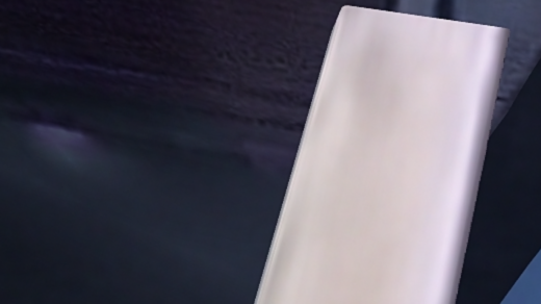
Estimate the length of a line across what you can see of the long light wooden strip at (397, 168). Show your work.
True span ≈ 2.7 cm
Opposite edges: (298, 149), (478, 185)
Span in pixels = √((478 - 298)² + (185 - 149)²) = 184 px
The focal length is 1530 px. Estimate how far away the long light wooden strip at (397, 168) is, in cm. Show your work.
Distance from the camera = focal length × true span / span in pixels = 1530 × 2.7 / 184 = 22.5 cm
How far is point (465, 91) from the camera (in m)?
0.235
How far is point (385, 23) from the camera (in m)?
0.243
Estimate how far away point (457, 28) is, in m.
0.242
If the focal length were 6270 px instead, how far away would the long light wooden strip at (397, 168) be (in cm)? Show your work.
Distance from the camera = focal length × true span / span in pixels = 6270 × 2.7 / 184 = 92.0 cm
